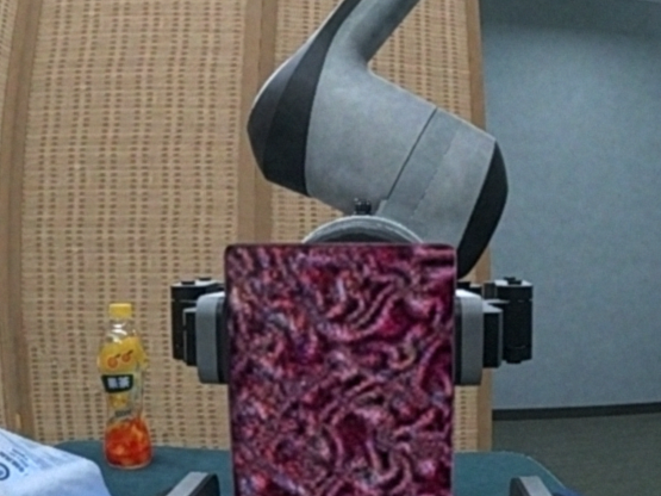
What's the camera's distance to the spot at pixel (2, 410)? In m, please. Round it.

1.00 metres

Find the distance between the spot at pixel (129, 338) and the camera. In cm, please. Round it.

74 centimetres

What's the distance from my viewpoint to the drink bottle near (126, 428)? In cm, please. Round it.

73 centimetres

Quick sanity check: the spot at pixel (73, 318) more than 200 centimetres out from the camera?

No

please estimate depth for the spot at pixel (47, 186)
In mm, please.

1060 millimetres

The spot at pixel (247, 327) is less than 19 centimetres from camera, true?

Yes

